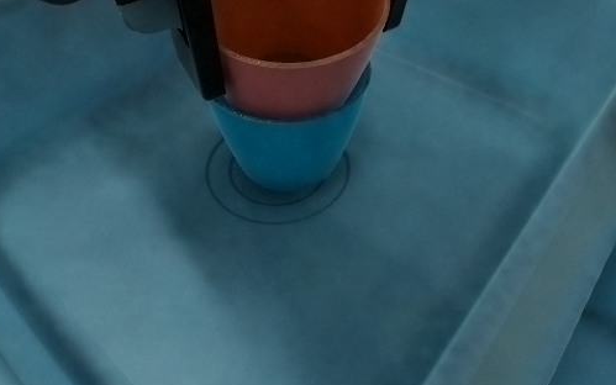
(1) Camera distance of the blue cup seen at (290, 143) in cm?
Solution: 14.0cm.
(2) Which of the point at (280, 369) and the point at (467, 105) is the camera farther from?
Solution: The point at (467, 105).
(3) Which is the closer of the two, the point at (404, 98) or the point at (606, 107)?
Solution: The point at (606, 107).
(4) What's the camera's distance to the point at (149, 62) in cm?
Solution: 20.1cm.
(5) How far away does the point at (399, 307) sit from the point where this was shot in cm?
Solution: 14.2cm.
